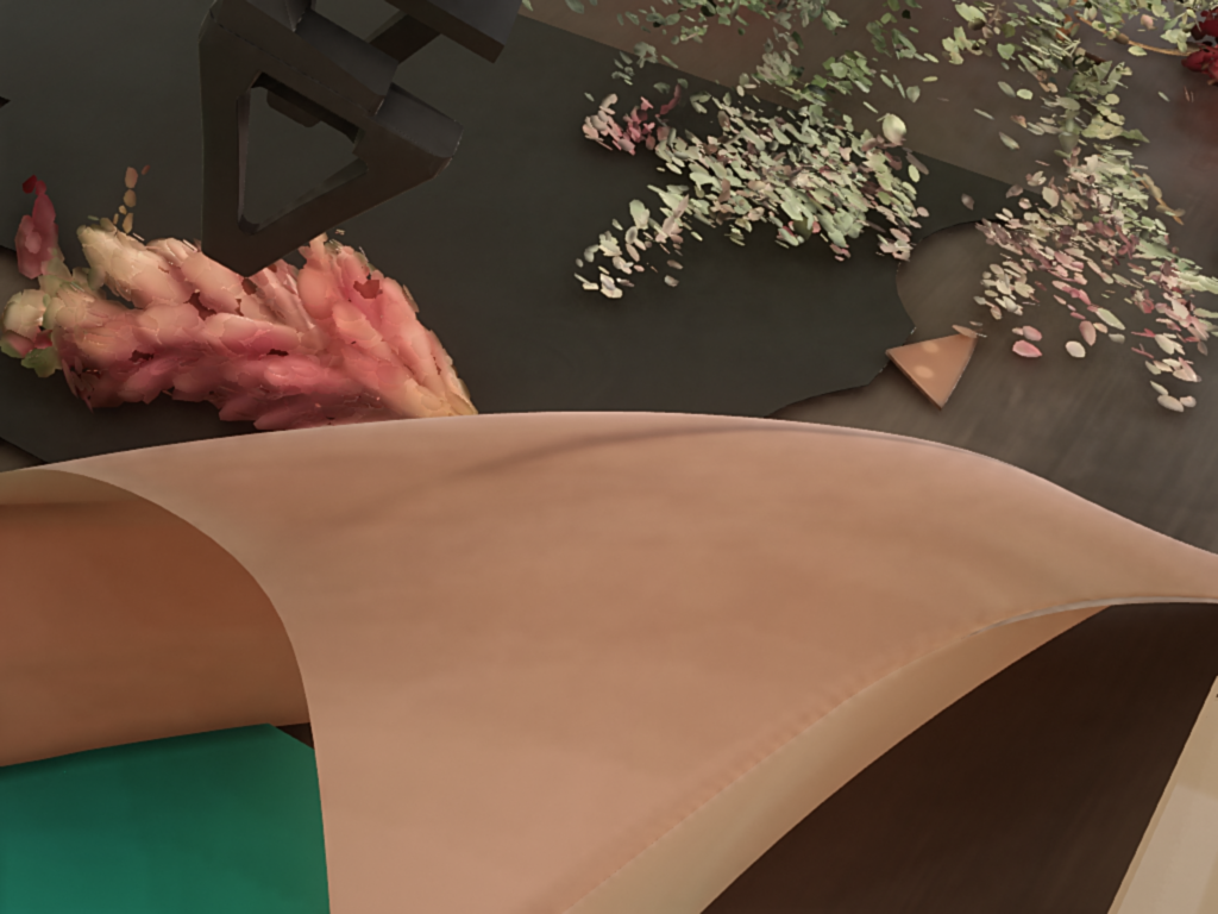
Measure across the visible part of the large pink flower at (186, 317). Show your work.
Physical size ≈ 12.2 cm
Edges: (39, 289), (457, 371)
Size in pixels = √((457 - 39)² + (371 - 289)²) = 426 px
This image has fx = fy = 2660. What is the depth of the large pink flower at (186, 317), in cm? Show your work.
Depth = focal length · physical size / size in pixels = 2660 · 12.2 / 426 = 76.2 cm
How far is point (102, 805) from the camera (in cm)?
62.2
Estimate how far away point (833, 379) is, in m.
0.81
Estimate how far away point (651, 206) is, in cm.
88.5
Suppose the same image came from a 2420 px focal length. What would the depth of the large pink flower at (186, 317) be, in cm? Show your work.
Depth = focal length · physical size / size in pixels = 2420 · 12.2 / 426 = 69.3 cm
